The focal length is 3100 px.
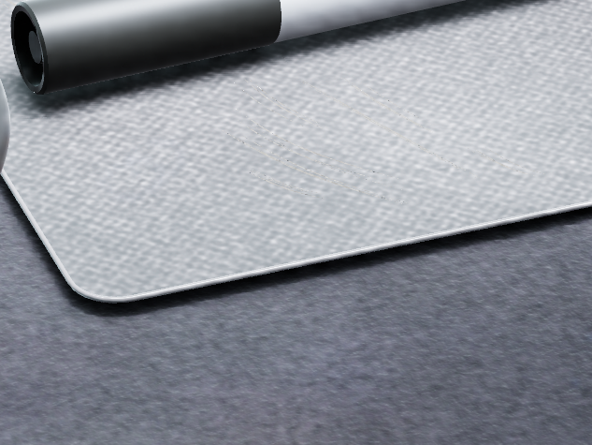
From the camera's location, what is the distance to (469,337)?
506 mm

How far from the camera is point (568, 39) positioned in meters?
0.583

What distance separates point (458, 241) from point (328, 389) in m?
0.049

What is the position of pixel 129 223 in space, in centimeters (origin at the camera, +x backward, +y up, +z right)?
(-52.7, 0.0, -2.8)

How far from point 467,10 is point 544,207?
0.070 meters

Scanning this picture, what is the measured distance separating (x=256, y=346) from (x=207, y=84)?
0.258ft

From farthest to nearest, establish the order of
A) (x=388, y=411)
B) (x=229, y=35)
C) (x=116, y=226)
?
(x=229, y=35) > (x=116, y=226) > (x=388, y=411)

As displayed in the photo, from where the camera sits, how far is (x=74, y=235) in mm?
524

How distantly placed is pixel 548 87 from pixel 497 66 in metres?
0.012

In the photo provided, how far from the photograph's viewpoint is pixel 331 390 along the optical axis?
494mm

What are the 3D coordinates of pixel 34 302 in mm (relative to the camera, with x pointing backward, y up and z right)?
(-513, -13, -43)

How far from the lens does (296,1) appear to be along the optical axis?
22.36 inches

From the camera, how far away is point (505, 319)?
51.1 cm

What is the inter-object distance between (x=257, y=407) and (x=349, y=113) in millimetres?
86

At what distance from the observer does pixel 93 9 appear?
1.816 ft

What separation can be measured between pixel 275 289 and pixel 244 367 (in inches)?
0.91

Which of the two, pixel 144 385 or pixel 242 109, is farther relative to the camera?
pixel 242 109

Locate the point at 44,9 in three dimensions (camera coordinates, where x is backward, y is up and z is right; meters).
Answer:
(-0.552, 0.038, -0.045)

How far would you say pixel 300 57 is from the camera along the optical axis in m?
0.576

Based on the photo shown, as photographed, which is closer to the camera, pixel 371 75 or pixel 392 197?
pixel 392 197

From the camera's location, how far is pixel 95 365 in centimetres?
49.8

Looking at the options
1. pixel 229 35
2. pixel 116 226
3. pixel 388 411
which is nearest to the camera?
pixel 388 411

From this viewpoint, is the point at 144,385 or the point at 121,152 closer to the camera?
the point at 144,385
